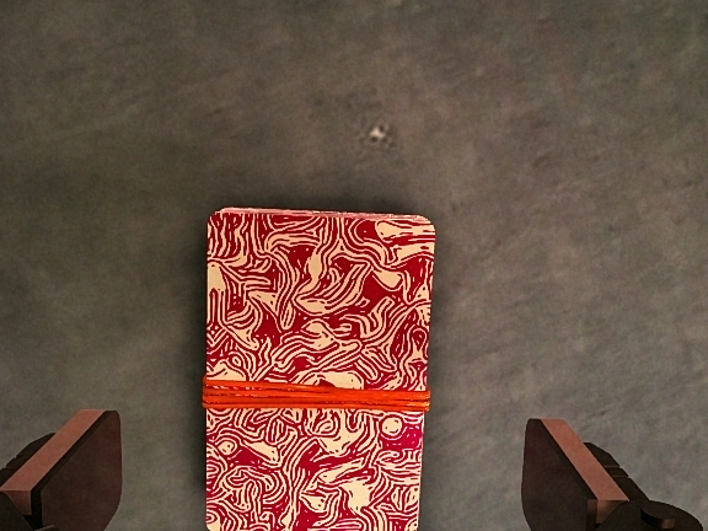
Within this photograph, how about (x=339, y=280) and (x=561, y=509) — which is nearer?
(x=561, y=509)

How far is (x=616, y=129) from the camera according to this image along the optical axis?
18.7 centimetres

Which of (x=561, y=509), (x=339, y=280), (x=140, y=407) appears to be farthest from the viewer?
(x=140, y=407)

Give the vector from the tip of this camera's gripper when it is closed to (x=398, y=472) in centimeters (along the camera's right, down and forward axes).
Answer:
(1.9, 1.7, 3.6)

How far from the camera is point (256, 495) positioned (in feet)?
0.62

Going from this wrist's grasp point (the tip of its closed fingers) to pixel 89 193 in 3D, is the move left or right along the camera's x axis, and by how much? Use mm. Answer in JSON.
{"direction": "left", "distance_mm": 66}

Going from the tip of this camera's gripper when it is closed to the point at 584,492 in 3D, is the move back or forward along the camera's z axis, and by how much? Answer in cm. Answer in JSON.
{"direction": "back", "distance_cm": 4.1}

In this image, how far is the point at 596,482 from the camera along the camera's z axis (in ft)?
0.37

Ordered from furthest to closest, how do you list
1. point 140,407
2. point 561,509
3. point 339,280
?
point 140,407 > point 339,280 > point 561,509

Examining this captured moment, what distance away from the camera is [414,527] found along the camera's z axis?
191 mm

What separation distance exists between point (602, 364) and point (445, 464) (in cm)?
5.5

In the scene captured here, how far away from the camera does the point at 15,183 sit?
188 millimetres

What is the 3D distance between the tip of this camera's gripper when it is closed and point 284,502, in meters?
0.05

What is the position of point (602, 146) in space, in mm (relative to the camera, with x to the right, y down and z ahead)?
(69, -33, 188)

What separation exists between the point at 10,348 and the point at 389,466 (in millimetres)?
112

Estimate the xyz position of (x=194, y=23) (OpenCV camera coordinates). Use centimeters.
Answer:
(-4.2, -6.4, 18.2)

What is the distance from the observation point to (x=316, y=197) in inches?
7.46

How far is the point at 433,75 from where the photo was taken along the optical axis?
0.605ft

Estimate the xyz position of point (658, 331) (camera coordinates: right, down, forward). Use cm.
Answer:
(8.8, 1.9, 19.7)

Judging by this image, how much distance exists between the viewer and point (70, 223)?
190 millimetres

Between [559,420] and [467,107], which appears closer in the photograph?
[559,420]

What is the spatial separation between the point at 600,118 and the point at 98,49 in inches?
5.36

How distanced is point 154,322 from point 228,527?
0.06 m

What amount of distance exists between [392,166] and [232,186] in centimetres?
4.4

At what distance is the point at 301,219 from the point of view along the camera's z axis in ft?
0.57

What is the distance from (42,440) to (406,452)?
0.09 meters
